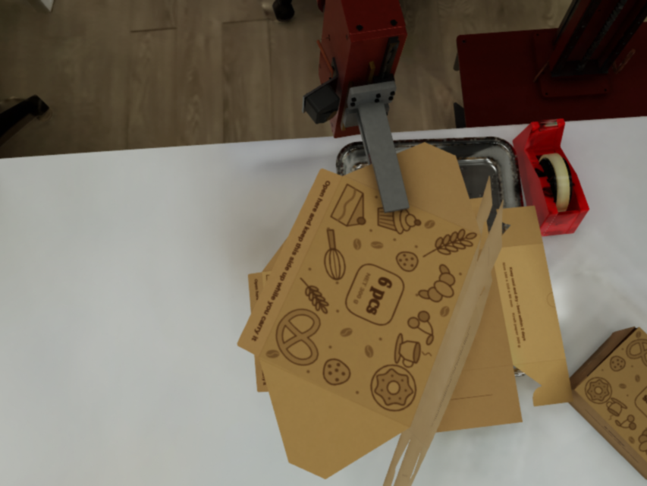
1. How far into the scene is the closed brown printed box at <634, 397>, counting from the camera? Roughly is fine.
0.79 metres
2. From where the camera is, is point <586, 115> the more distant one compared to the unfolded cardboard box at <393, 348>? Yes or no?
Yes
3. distance camera the tape roll at <562, 193>
Roughly is fine.
0.84 metres
4. Give the 3D distance separating the closed brown printed box at <634, 397> and the tape roll at <562, 193>. Roughly is fine.
0.29 metres
5. From this vantage point, how far off is point <283, 393>? Roughly is fine.
0.44 metres
6. what's the real distance the unfolded cardboard box at <393, 348> to point <328, 231>
Roughly is fine.
0.10 metres
7. Camera-to-point <391, 214> range? Roughly is fine.
0.49 metres
8. what is distance of point <371, 379> to the camera
Roughly is fine.
0.45 metres
